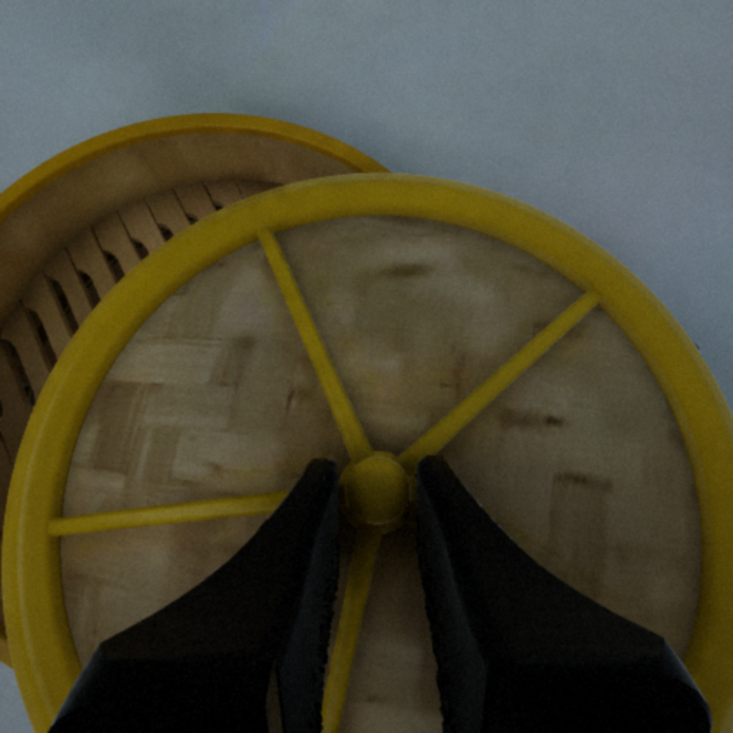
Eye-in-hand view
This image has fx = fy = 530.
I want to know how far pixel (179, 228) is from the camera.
23.8 centimeters
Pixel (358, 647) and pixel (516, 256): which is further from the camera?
Pixel (516, 256)
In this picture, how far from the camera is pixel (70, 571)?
14.1 centimeters
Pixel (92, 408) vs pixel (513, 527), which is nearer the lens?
Pixel (513, 527)
